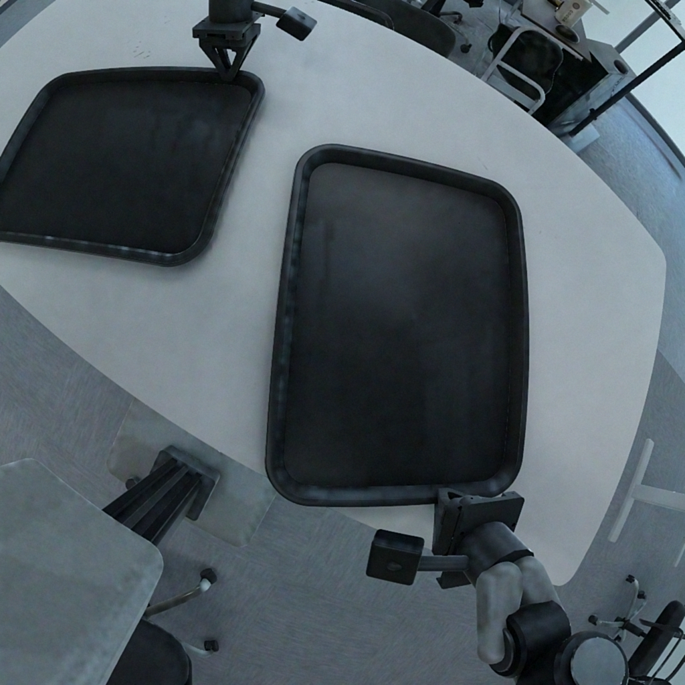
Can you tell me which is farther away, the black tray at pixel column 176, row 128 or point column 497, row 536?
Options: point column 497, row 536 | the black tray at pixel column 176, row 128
the black tray at pixel column 176, row 128
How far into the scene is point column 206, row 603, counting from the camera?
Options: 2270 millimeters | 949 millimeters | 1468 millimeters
949 millimeters
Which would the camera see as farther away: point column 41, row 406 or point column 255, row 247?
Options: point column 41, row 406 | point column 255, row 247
point column 41, row 406
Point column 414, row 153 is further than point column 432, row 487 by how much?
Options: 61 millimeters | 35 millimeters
61 millimeters
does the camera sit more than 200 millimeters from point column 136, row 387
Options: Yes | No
Yes
